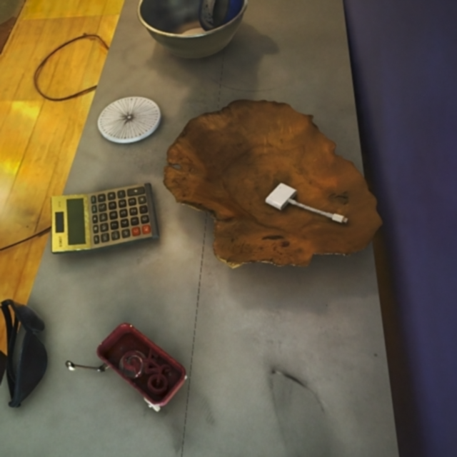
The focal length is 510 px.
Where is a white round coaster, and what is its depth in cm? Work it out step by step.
Position in the image: (137, 125)
Opposite edges: (99, 129), (159, 109)
Span in pixels = sqrt((159 - 99)^2 + (129 - 109)^2) = 63 px
Actual span ≈ 10.4 cm
Distance = focal length * actual span / span in pixels = 510 * 10.4 / 63 = 84.2 cm
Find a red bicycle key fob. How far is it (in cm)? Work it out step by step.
Position in the image: (141, 360)
Opposite edges: (125, 354), (167, 378)
Span in pixels = sqrt((167 - 125)^2 + (378 - 354)^2) = 48 px
Actual span ≈ 5.3 cm
Distance = focal length * actual span / span in pixels = 510 * 5.3 / 48 = 56.3 cm
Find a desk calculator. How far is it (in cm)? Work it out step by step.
Position in the image: (93, 227)
Opposite edges: (51, 227), (155, 212)
Span in pixels = sqrt((155 - 51)^2 + (227 - 212)^2) = 105 px
Actual span ≈ 14.1 cm
Distance = focal length * actual span / span in pixels = 510 * 14.1 / 105 = 68.5 cm
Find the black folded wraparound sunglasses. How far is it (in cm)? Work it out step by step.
Position in the image: (27, 366)
Opposite edges: (21, 303), (29, 394)
Span in pixels = sqrt((29 - 21)^2 + (394 - 303)^2) = 91 px
Actual span ≈ 10.8 cm
Distance = focal length * actual span / span in pixels = 510 * 10.8 / 91 = 60.5 cm
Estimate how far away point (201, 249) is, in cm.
67.8
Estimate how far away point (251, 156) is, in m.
0.751
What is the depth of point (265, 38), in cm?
93.9
